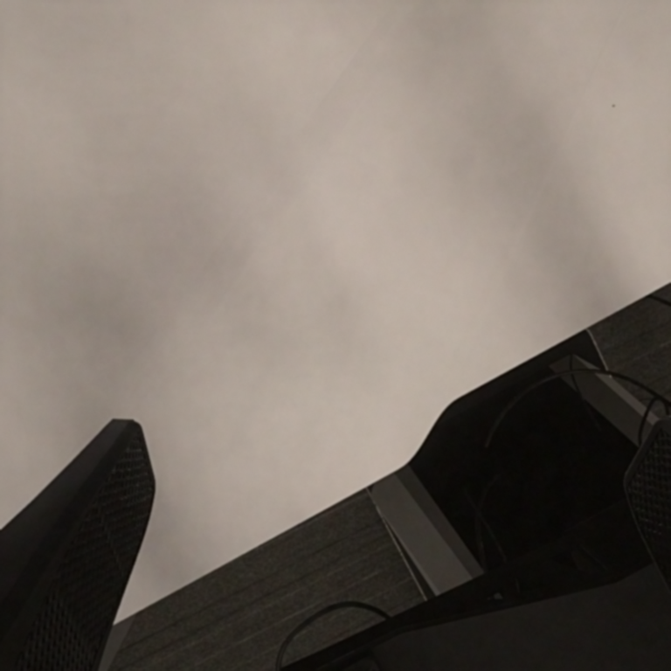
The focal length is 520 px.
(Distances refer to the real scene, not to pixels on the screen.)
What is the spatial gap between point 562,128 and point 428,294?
14.9 centimetres

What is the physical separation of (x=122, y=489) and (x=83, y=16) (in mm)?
360

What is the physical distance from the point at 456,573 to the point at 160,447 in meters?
0.520

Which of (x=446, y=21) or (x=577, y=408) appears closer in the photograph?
(x=446, y=21)

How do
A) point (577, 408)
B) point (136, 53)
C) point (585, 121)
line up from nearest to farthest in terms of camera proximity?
1. point (136, 53)
2. point (585, 121)
3. point (577, 408)

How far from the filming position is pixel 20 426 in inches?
13.88

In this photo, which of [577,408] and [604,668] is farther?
[577,408]

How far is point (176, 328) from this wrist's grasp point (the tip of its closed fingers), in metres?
0.278

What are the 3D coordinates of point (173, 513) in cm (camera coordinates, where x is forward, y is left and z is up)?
(36.4, 11.4, -12.5)

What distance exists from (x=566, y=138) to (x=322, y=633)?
113.8 cm

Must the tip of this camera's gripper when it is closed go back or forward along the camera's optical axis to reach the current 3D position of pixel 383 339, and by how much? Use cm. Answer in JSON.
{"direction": "forward", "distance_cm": 25.8}

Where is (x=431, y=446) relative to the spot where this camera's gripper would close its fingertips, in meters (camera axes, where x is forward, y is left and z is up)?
(0.819, -0.159, -0.172)

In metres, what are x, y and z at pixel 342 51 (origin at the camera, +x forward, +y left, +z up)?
(0.348, -0.004, 0.191)

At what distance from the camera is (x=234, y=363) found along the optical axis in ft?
1.178

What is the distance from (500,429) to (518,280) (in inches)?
22.71

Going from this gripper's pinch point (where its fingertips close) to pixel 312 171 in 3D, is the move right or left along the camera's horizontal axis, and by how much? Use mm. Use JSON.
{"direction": "left", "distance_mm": 28}

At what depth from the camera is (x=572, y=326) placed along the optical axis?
37.3cm

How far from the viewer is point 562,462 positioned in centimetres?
77.6

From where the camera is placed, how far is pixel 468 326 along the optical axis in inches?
14.49

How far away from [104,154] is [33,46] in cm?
8.0

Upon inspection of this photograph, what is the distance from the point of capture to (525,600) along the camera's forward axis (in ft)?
1.162

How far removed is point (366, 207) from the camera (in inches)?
14.06

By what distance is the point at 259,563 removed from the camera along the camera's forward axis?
112.7cm

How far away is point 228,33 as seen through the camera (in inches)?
13.49

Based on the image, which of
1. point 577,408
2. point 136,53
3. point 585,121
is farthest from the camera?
point 577,408

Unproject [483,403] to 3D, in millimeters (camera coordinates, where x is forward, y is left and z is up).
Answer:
(961, -275, -126)

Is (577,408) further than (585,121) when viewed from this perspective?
Yes
